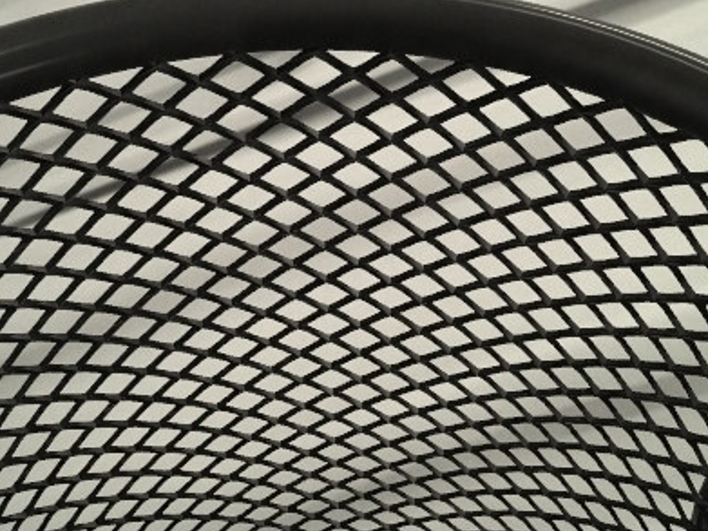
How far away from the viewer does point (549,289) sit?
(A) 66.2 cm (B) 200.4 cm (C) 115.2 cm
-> A
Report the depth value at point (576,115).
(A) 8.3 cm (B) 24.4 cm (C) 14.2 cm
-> A
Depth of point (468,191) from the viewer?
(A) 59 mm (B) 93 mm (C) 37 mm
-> B
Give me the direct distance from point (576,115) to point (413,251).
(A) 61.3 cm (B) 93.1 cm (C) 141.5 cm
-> A
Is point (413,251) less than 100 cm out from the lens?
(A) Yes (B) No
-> A
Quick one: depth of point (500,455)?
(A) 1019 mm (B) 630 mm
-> B
